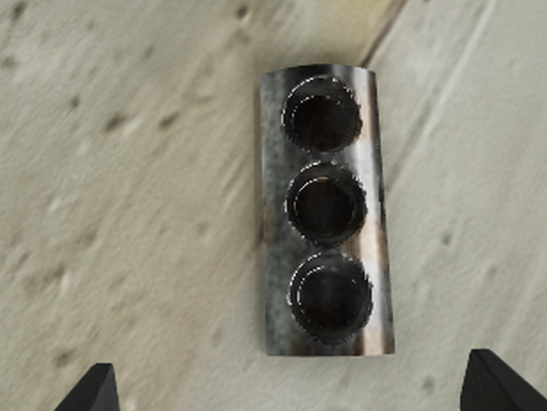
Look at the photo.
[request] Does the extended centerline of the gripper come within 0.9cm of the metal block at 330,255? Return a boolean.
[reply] False
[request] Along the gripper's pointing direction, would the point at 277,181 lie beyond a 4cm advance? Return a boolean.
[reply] True
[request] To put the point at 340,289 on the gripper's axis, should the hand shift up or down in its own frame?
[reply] Down.
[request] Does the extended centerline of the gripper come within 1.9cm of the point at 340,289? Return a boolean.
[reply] False
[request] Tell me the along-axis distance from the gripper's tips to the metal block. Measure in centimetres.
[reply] 5.1cm.
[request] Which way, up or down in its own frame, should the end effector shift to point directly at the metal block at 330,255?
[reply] Down.
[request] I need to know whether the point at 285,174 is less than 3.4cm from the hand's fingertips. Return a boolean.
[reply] False
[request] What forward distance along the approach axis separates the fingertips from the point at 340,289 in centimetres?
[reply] 5.0cm.
